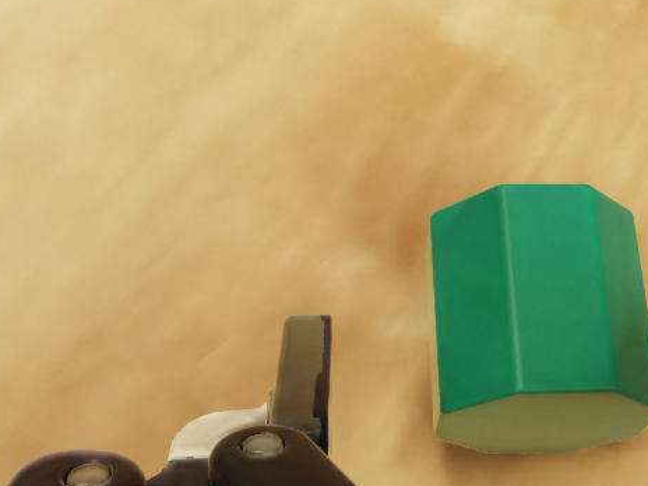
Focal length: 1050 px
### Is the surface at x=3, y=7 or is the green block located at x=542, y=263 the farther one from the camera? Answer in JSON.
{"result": "surface at x=3, y=7"}

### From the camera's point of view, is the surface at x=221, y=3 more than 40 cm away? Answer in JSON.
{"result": false}

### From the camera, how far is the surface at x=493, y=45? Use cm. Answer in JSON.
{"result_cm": 24.0}

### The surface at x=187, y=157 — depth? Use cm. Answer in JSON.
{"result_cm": 22.7}

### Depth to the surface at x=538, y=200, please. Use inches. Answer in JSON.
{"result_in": 7.0}

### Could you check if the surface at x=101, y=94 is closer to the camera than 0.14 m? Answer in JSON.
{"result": false}

